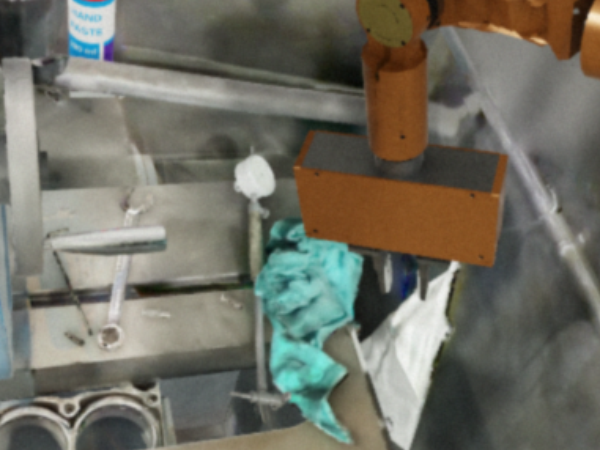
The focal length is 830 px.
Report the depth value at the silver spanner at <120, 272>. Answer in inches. I'd say 37.3 inches.
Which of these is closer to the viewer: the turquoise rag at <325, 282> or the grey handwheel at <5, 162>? The grey handwheel, by the look of it.
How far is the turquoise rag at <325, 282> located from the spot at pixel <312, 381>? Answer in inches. My estimate is 4.9 inches.
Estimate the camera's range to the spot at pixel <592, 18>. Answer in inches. 17.6 inches from the camera.
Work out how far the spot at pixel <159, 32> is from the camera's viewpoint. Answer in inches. Somewhere near 39.2 inches.
